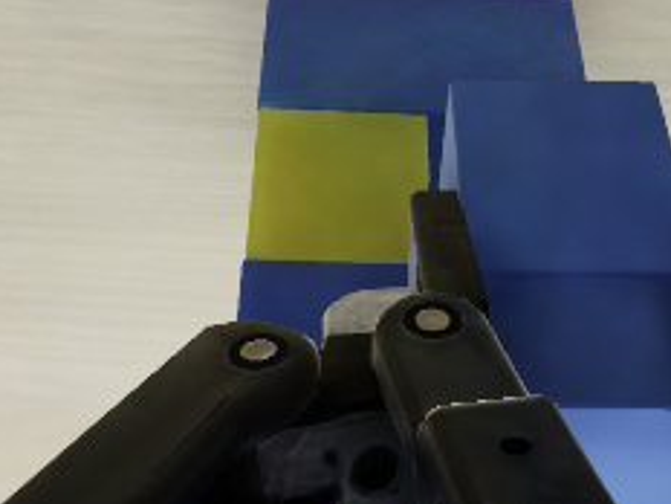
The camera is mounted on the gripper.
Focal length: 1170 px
If I'm looking through this camera, how far away is the yellow toy block @ (x=302, y=154), in centimetres? Tell me briefly.
The camera is 20.7 cm from the yellow toy block @ (x=302, y=154).
If I'm looking through this camera, how far away is the point at (x=371, y=192), in centimetres? Tell me briefly.
The camera is 20.1 cm from the point at (x=371, y=192).
If I'm looking through this camera, how far away is the point at (x=235, y=146), in centimetres? Tell me briefly.
The camera is 30.0 cm from the point at (x=235, y=146).
